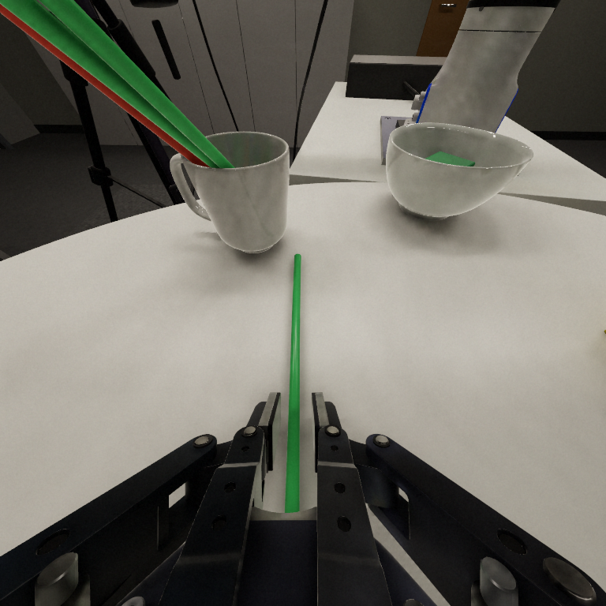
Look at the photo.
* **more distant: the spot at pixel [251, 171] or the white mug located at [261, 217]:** The white mug located at [261, 217].
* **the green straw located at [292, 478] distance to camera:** 11.5 cm.
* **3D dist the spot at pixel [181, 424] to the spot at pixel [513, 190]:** 56.0 cm.
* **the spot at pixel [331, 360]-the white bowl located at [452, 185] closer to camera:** The spot at pixel [331, 360].
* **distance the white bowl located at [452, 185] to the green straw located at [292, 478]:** 29.4 cm.
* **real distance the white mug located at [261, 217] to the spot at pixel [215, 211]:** 4.2 cm.
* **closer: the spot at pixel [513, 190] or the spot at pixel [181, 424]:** The spot at pixel [181, 424].
